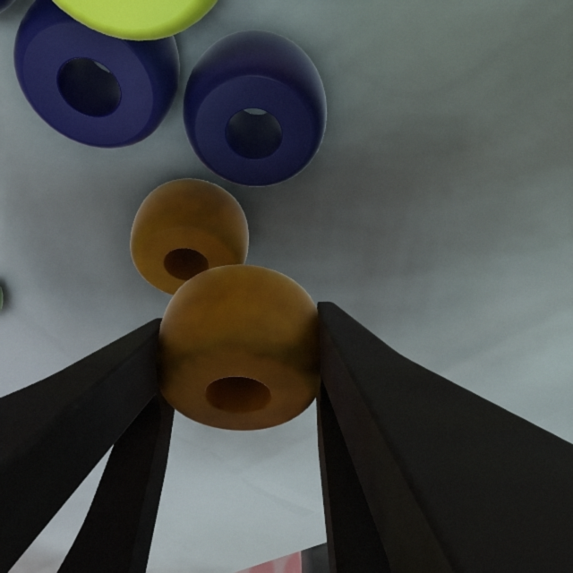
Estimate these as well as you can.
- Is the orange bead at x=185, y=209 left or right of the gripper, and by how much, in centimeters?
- Left 1.5 centimeters.
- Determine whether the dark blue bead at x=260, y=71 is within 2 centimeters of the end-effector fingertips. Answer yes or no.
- No.
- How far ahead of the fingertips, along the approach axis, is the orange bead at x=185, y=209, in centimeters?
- 3.0 centimeters.
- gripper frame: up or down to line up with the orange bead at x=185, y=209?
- Up.
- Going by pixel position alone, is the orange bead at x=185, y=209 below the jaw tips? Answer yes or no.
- No.
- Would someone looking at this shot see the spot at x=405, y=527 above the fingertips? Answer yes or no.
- No.
